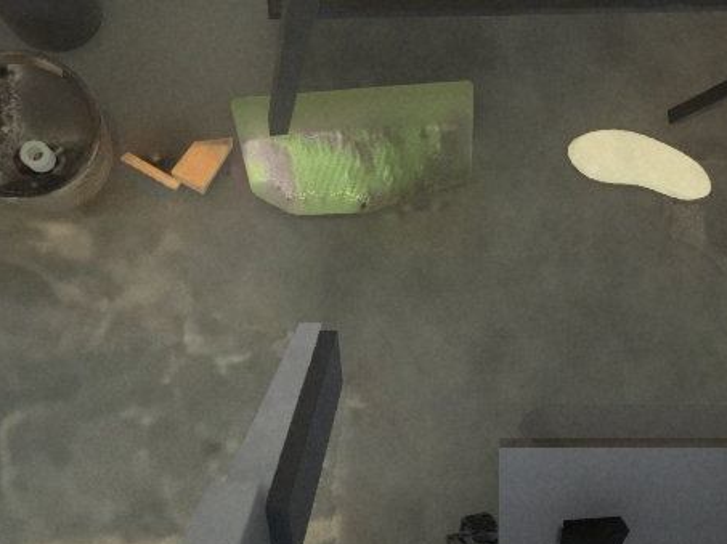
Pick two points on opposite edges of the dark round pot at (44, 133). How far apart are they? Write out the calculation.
Actual span ≈ 23.8 cm
Edge pixels: (41, 54), (41, 211)
Span in the image = 211 - 54 = 157 px
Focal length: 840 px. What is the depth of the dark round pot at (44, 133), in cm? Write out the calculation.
Depth = focal length × actual span / span in the image = 840 × 23.8 / 157 = 127.3 cm
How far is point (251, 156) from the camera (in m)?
1.385
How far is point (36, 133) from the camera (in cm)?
121.6
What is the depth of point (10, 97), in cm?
120.9
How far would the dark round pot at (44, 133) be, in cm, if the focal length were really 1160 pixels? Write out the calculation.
Depth = focal length × actual span / span in the image = 1160 × 23.8 / 157 = 175.8 cm
